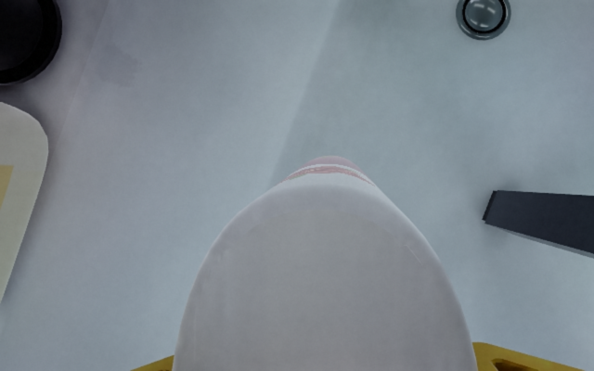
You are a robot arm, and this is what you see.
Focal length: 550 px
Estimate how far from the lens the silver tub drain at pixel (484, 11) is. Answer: 657 millimetres
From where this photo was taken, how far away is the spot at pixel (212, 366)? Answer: 63 millimetres
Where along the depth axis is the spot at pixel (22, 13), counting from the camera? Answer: 194 millimetres
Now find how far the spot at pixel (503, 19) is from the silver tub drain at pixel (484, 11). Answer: 27 millimetres
